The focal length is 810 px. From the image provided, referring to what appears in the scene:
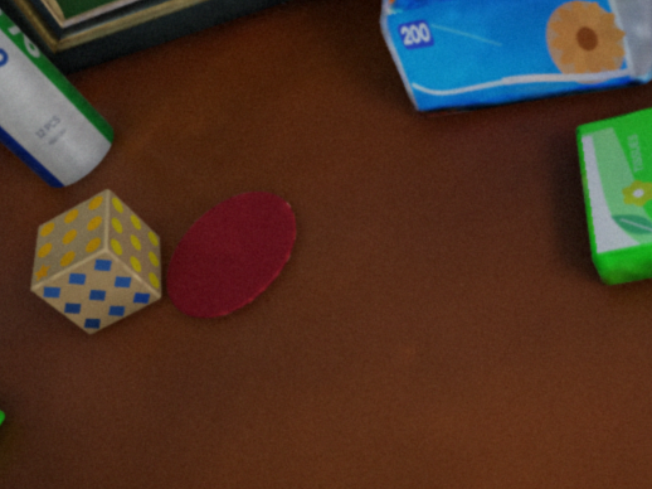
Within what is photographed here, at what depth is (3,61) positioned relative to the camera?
56.0 centimetres

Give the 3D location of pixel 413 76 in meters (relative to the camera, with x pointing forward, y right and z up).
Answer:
(0.462, 0.051, 0.098)

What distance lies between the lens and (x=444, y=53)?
17.48 inches

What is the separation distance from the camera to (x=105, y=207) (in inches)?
19.30

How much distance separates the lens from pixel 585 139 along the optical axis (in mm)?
388

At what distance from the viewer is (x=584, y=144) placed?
38.6cm

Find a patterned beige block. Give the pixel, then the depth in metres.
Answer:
(116, 267), 0.476 metres

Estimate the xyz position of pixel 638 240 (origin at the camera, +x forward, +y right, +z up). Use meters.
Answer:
(0.343, 0.133, 0.002)

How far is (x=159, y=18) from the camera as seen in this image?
67.2 centimetres

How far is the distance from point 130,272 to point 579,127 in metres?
0.27

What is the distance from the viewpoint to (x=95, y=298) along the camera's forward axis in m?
0.49

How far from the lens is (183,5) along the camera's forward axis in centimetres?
65.9
